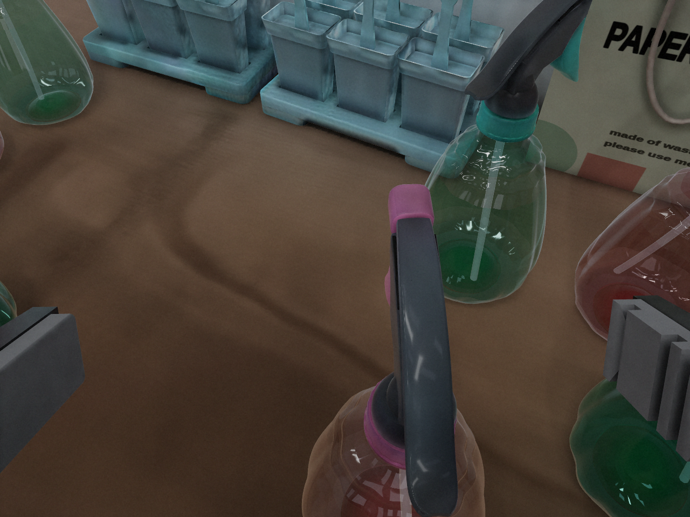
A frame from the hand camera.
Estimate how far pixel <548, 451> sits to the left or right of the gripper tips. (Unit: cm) Just about 12.0 centimeters right.
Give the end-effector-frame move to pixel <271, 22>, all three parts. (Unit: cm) The move is 5.7 centimeters left, 9.7 centimeters up and 40.5 centimeters forward.
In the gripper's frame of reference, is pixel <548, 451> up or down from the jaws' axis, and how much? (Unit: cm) Pixel <548, 451> is 16.1 centimeters down.
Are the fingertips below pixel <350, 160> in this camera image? Yes.
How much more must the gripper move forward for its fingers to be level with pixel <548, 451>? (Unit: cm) About 19.3 centimeters along the axis.
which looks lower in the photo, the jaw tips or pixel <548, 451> In the photo, pixel <548, 451> appears lower than the jaw tips.
